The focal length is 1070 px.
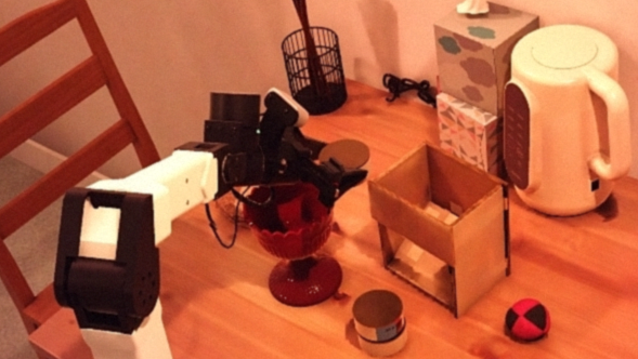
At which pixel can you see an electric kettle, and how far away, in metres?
(584, 95), 1.439 metres

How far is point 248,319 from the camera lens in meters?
1.531

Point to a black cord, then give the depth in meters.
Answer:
(414, 84), 1.836 meters

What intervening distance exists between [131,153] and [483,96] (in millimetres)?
1315

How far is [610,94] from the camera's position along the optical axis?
1.394 m

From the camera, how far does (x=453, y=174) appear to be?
1487mm

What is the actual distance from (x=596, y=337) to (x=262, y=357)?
0.452 metres

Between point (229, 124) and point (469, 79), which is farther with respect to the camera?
point (469, 79)

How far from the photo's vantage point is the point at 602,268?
4.934 ft

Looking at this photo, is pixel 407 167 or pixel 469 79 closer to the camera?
pixel 407 167

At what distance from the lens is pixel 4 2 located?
266.8 centimetres

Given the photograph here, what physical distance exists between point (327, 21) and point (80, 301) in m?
0.993

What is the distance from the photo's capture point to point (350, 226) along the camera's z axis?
1.649m

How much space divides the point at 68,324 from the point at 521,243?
677mm

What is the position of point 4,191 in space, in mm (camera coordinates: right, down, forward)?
(-898, 36, 3076)

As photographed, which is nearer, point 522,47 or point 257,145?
point 257,145

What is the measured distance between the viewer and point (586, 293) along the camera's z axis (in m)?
1.473

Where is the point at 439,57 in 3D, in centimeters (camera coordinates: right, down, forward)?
(18.4, -18.6, 163.5)

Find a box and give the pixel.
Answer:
(444, 224)

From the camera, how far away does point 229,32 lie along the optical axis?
6.951 feet
